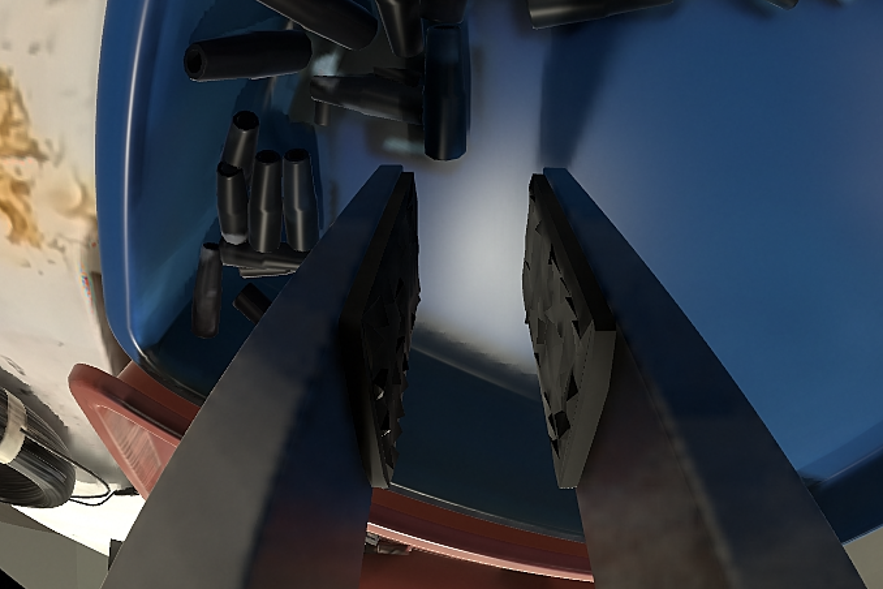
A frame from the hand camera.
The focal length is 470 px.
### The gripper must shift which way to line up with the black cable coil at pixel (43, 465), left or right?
Left.

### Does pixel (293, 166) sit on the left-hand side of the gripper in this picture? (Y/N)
Y.

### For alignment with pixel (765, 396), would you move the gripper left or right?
Right.

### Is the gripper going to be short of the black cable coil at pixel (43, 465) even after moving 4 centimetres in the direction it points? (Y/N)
N.

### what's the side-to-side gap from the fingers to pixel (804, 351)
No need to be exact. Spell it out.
Ten centimetres right.

